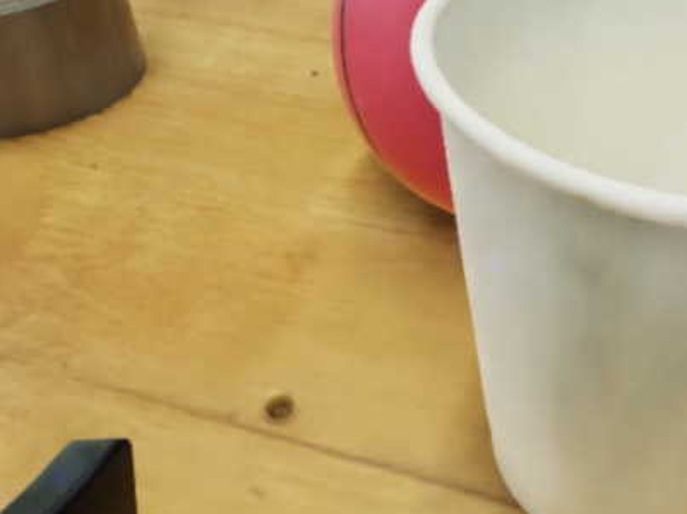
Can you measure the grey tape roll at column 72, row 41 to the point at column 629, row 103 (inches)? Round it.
8 inches.
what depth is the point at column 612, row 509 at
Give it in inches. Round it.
6 inches.
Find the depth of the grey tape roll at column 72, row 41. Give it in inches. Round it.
12 inches.
